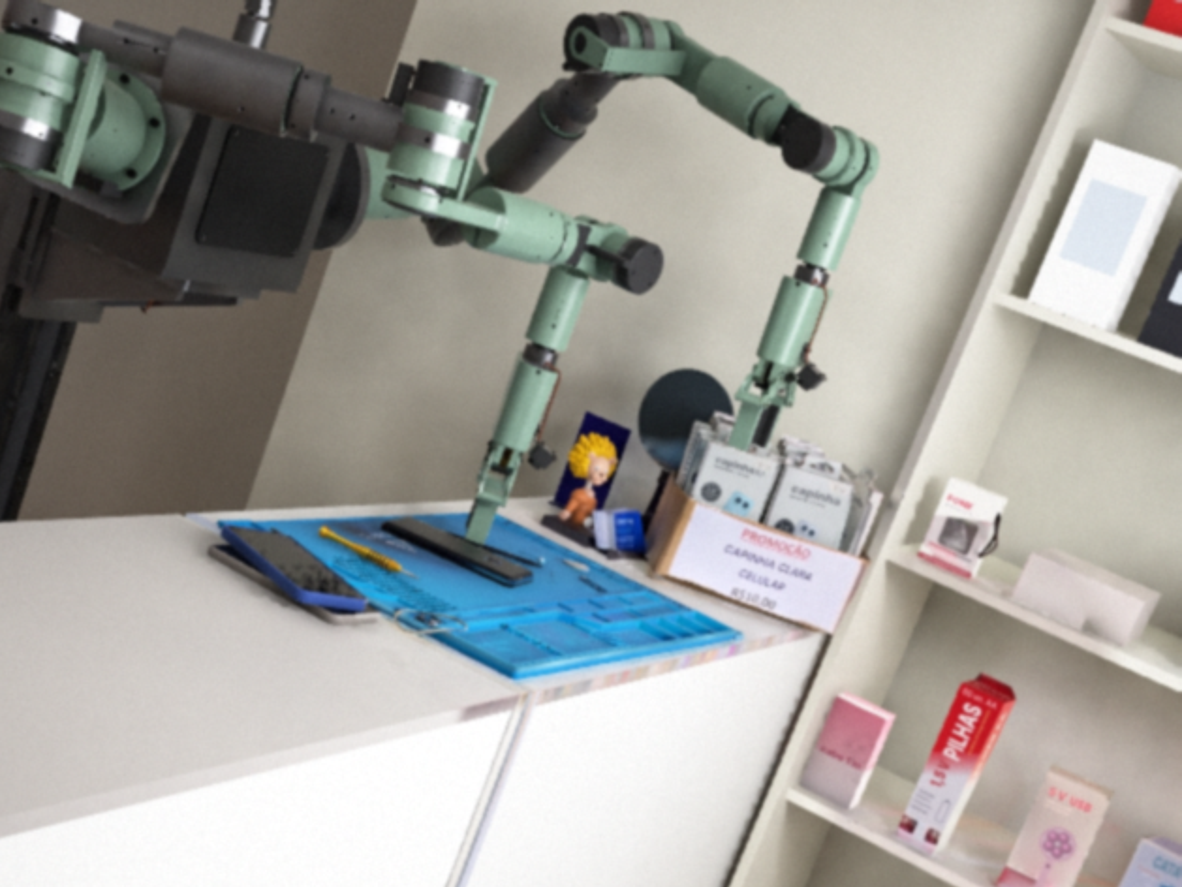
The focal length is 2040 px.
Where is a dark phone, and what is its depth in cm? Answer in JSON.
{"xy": [243, 566], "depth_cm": 184.4}
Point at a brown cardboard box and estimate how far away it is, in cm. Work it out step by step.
Pixel: (805, 591)
Endpoints: (652, 517), (851, 600)
Apparent size = sqrt((851 - 652)^2 + (600 - 517)^2) = 216 px
Physical size ≈ 26.3 cm
Depth = focal length * physical size / apparent size = 2040 * 26.3 / 216 = 248.4 cm
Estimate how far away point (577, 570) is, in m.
2.328
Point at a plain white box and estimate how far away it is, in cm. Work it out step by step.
Pixel: (1119, 622)
Endpoints: (1024, 568), (1147, 623)
Apparent size = sqrt((1147 - 1024)^2 + (623 - 568)^2) = 135 px
Physical size ≈ 17.1 cm
Depth = focal length * physical size / apparent size = 2040 * 17.1 / 135 = 258.4 cm
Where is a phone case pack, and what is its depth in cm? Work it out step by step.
Pixel: (743, 476)
Endpoints: (700, 462), (768, 487)
Apparent size = sqrt((768 - 700)^2 + (487 - 462)^2) = 72 px
Physical size ≈ 8.5 cm
Depth = focal length * physical size / apparent size = 2040 * 8.5 / 72 = 240.8 cm
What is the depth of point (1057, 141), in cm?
242.3
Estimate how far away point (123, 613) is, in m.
1.629
